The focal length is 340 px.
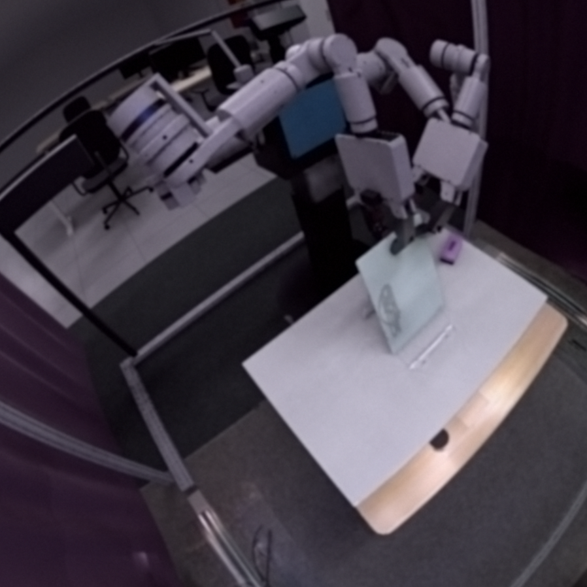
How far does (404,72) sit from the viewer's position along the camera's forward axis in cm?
86.6

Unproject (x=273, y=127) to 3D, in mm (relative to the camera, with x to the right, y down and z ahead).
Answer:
(-46, -428, 801)

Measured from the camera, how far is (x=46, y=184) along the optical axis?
1049 millimetres

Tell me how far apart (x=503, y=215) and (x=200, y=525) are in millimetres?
2265

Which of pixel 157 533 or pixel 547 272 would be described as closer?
pixel 157 533

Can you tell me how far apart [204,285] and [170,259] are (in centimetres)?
46.1

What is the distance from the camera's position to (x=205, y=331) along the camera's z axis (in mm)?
1875

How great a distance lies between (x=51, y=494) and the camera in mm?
788

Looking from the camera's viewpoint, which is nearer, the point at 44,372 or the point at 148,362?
the point at 44,372

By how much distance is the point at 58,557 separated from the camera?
620 mm

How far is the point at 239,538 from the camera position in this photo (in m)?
1.15

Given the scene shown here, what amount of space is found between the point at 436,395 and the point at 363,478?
0.885ft

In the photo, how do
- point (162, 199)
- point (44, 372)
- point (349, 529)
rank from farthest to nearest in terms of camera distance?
point (44, 372), point (349, 529), point (162, 199)

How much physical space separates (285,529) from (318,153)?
138.6cm

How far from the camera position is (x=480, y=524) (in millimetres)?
974

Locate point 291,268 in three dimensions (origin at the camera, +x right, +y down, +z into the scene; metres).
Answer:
(-0.011, -0.122, 1.652)

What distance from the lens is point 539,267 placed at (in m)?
1.60

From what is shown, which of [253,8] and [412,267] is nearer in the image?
[412,267]

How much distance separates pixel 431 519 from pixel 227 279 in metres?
1.72

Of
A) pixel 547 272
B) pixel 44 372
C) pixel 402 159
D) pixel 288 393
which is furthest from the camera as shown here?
pixel 547 272

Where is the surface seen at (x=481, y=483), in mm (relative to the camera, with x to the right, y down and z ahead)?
(774, 747, 1075)

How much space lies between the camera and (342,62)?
0.48 m

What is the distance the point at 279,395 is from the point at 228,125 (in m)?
0.67
